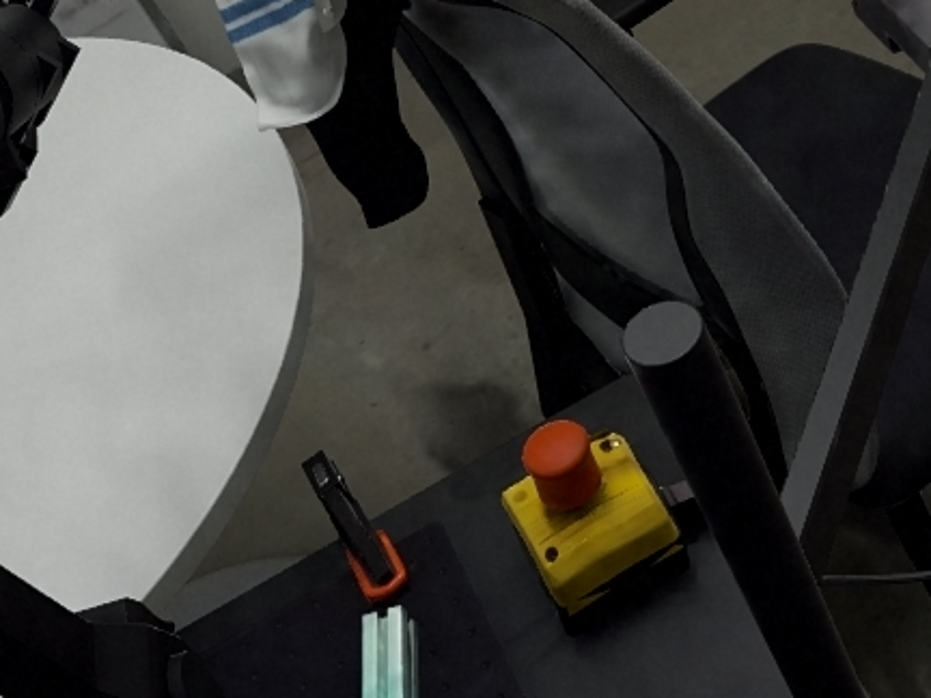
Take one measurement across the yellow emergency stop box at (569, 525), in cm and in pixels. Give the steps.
True size ≈ 8.2 cm
Opposite edges: (523, 550), (654, 481)
Apparent size = sqrt((654 - 523)^2 + (550 - 481)^2) = 148 px
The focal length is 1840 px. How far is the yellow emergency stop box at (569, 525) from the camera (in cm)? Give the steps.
Distance = focal length * true size / apparent size = 1840 * 8.2 / 148 = 101.9 cm
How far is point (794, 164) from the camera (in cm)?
176.0
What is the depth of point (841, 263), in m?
1.66
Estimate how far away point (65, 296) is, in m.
1.56
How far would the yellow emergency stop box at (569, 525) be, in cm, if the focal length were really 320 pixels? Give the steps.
Distance = focal length * true size / apparent size = 320 * 8.2 / 148 = 17.7 cm
